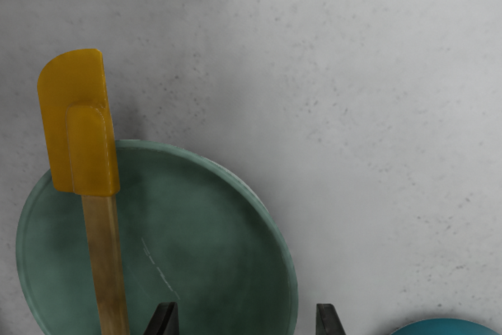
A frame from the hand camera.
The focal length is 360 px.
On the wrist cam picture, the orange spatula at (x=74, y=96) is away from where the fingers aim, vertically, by 8.4 centimeters up.
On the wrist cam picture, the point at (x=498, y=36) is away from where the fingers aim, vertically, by 11.9 centimeters up.
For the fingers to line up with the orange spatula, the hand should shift 8.3 centimeters to the left.
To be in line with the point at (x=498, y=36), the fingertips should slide 14.6 centimeters to the right.
